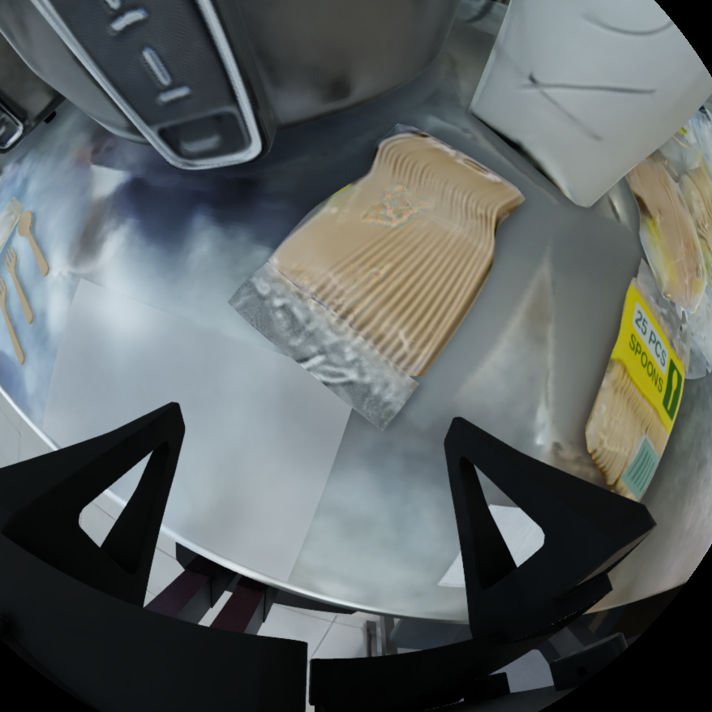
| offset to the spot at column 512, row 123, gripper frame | 0.139 m to the right, 0.136 m up and 0.131 m forward |
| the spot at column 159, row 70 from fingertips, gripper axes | 0.071 m to the left, 0.139 m up and 0.053 m forward |
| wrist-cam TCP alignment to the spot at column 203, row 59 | 0.049 m to the left and 0.139 m up |
